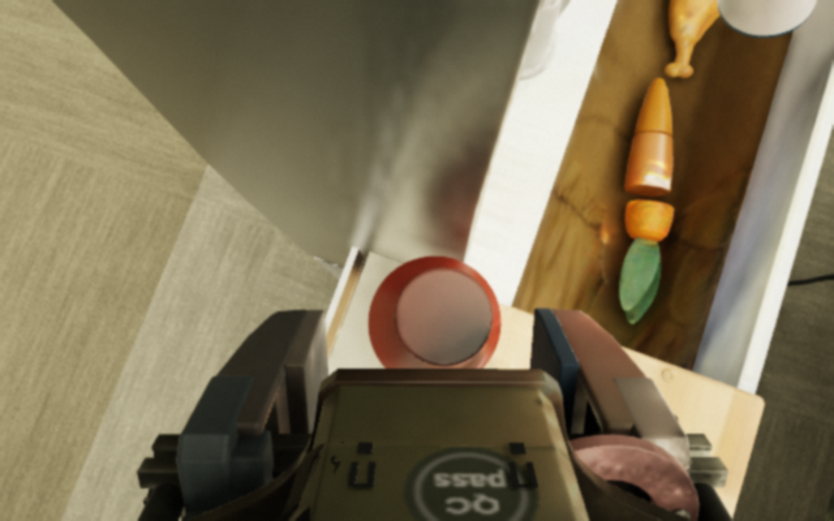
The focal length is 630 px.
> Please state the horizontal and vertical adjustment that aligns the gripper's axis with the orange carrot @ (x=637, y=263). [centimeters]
right by 16.5, then down by 11.1
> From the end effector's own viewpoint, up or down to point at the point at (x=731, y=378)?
down
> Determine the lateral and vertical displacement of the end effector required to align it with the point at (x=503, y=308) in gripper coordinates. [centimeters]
right by 4.8, then down by 9.3
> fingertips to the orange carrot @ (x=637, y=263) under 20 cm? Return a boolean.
False
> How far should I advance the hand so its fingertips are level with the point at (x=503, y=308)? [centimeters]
20.2
